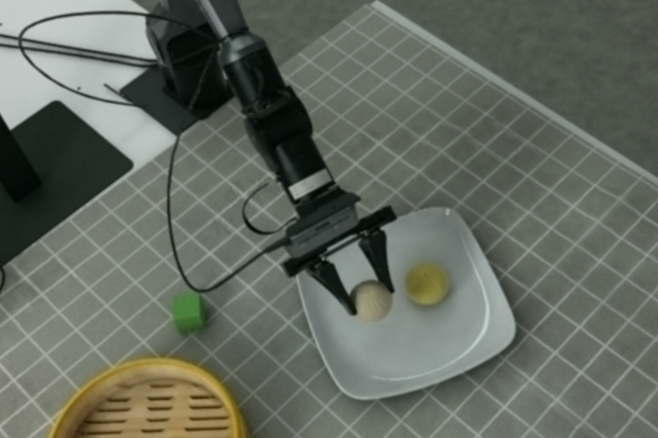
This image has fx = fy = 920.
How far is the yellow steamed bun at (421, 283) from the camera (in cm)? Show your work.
Actual size ≈ 5.4 cm
Edges: (404, 283), (447, 283)
Size in the image = 447 - 404 = 43 px
Distance from the camera = focal length * actual size / size in the image = 920 * 5.4 / 43 = 115.5 cm
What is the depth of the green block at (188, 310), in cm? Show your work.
Actual size ≈ 4.7 cm
Edges: (186, 294), (191, 330)
Size in the image = sqrt((191 - 186)^2 + (330 - 294)^2) = 36 px
Distance from the camera = focal length * actual size / size in the image = 920 * 4.7 / 36 = 120.1 cm
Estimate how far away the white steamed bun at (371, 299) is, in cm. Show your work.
Actual size ≈ 4.9 cm
Edges: (367, 280), (376, 321)
Size in the image = sqrt((376 - 367)^2 + (321 - 280)^2) = 42 px
Distance from the camera = focal length * actual size / size in the image = 920 * 4.9 / 42 = 107.3 cm
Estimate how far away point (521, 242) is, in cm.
120.6
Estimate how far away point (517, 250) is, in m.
1.20
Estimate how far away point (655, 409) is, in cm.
106.7
